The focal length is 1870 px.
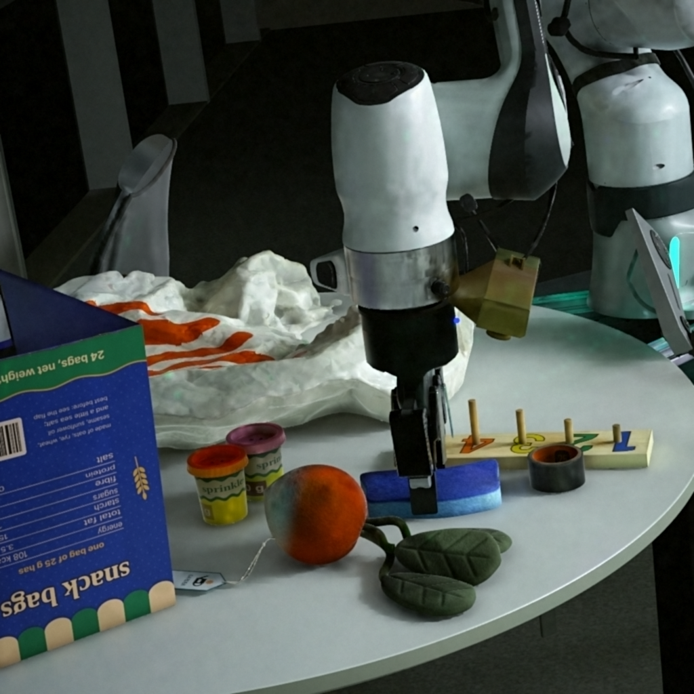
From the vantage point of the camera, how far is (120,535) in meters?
1.386

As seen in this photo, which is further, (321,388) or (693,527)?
(693,527)

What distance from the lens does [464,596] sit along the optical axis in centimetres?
135.6

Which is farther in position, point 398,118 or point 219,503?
point 219,503

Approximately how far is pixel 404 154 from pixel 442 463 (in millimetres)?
256

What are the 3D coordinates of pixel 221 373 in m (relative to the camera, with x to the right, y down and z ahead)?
(-0.111, 0.023, 1.659)

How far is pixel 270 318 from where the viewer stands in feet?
6.573

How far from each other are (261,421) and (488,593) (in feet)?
1.250

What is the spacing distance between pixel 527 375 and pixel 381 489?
0.311 metres

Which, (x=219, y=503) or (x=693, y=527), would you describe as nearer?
(x=219, y=503)

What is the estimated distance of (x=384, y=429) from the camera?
1715 mm

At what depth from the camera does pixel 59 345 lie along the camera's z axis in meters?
1.322

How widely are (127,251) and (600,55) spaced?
1.638 m

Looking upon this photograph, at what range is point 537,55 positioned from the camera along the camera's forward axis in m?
1.498

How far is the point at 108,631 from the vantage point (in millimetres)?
1399

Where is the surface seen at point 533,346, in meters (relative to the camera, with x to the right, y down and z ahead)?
(0.187, 0.000, 1.876)

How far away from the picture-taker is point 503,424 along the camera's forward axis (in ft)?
5.544
